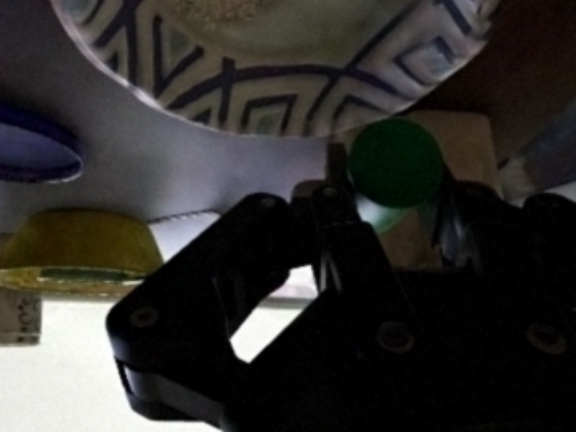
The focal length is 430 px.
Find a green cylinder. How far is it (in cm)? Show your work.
Position in the image: (406, 175)
Edges: (362, 130), (418, 205)
Size in the image = √((418 − 362)² + (205 − 130)²) = 94 px
Physical size ≈ 2.9 cm
Distance from the camera = focal length × physical size ÷ size in the image = 430 × 2.9 ÷ 94 = 13.3 cm
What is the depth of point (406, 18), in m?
0.176
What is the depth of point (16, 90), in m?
0.237
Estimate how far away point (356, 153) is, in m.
0.131
